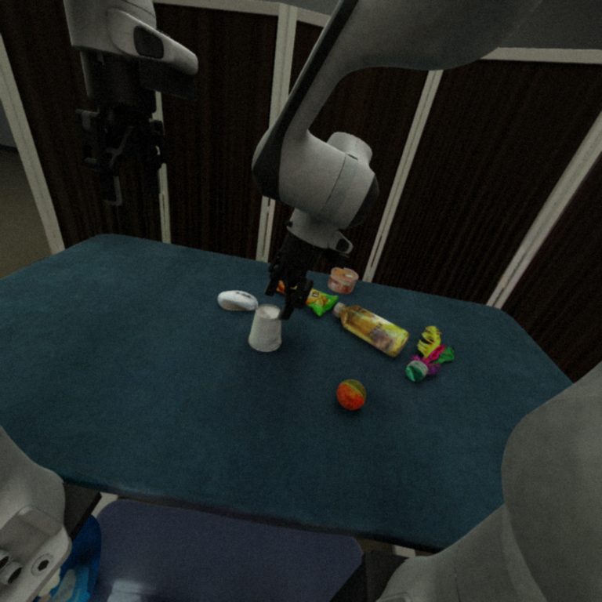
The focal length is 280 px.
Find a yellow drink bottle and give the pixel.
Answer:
(351, 316)

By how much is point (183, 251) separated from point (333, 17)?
0.817 meters

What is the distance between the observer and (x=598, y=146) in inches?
32.78

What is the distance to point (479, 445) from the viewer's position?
1.646 ft

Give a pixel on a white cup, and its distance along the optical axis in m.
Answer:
[263, 317], 0.576 m

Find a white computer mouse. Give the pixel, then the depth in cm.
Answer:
(233,297), 70.5 cm

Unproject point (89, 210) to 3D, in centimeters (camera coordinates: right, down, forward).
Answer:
(-96.6, -41.4, 129.3)

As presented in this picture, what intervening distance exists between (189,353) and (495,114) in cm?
122.7

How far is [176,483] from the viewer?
37.7 cm

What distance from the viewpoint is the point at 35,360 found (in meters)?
0.499

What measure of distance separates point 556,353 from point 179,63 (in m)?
1.462

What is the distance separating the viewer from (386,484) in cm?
42.0

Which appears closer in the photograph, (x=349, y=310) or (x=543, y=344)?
(x=349, y=310)

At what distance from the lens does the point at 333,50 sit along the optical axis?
0.851 ft

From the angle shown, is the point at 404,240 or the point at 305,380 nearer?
the point at 305,380

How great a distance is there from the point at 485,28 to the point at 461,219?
3.462 ft

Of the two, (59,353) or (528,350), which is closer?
(59,353)

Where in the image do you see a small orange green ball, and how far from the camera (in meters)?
(354, 395), 0.492 meters

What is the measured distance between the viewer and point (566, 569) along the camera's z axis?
8.4 cm

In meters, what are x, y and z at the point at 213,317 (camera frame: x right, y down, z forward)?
(-0.210, 0.040, 0.678)

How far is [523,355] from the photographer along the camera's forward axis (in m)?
0.757

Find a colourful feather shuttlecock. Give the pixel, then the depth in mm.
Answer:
(418, 371), 592 mm
